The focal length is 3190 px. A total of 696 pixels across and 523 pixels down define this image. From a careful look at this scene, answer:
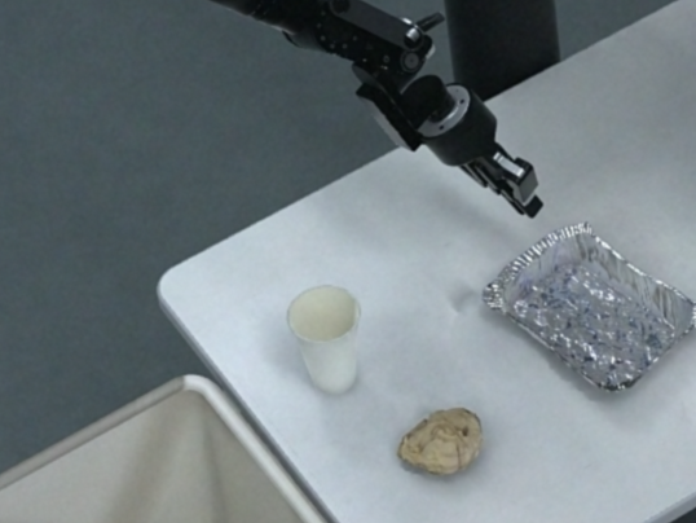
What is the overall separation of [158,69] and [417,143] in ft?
5.133

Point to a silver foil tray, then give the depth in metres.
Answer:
[582, 308], 3.487 metres

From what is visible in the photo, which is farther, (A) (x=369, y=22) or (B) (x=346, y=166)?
(B) (x=346, y=166)

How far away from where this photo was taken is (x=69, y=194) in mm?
4682

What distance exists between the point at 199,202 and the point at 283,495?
52.14 inches

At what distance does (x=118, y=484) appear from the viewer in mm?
3507

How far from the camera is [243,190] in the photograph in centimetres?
465.5

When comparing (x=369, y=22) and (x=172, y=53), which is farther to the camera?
(x=172, y=53)

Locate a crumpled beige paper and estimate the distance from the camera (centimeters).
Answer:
(426,442), 334.2 centimeters

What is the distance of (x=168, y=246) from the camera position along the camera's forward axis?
181.09 inches

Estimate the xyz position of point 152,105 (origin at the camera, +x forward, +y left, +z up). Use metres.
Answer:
(4.781, 0.292, 0.233)

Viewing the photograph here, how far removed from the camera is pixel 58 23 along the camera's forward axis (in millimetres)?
4910

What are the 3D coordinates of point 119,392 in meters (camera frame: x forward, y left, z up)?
(4.436, 0.317, -0.182)

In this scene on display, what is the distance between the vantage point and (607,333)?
346.1 cm

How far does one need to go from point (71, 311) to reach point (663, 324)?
51.29 inches

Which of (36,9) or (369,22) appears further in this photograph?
(36,9)

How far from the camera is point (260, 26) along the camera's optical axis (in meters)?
4.865

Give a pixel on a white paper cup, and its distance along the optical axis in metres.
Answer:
[335,324], 3.437 metres

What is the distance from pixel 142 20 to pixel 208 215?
41.9cm

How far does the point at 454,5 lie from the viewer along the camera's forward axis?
367.4 centimetres
